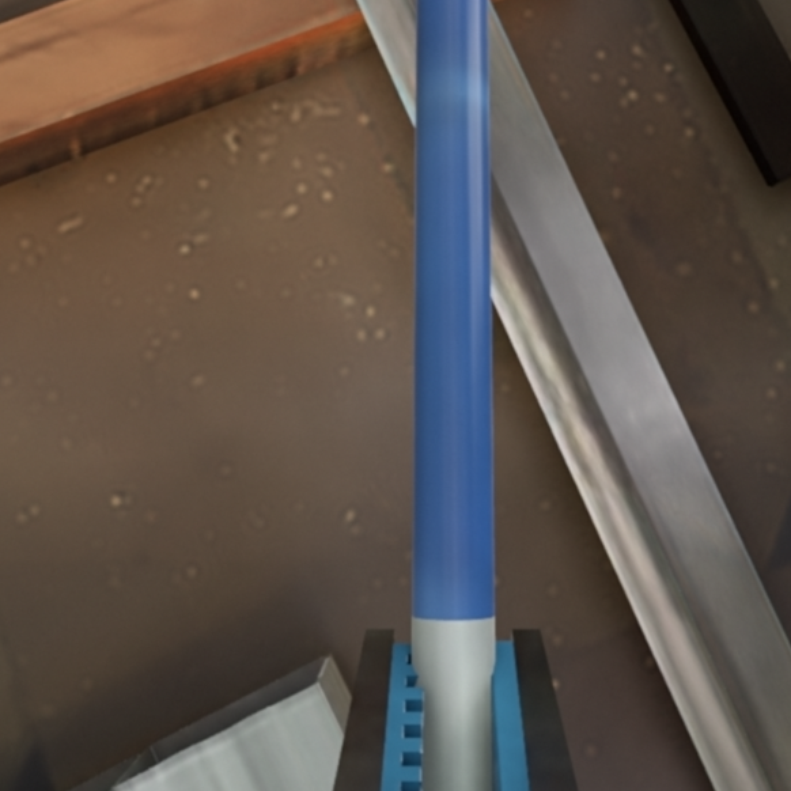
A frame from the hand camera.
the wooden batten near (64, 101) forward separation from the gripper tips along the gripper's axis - 22.7 centimetres
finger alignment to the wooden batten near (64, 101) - 13.1 centimetres left, 5.7 centimetres up
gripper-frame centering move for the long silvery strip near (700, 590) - 8.0 centimetres right, 8.9 centimetres down
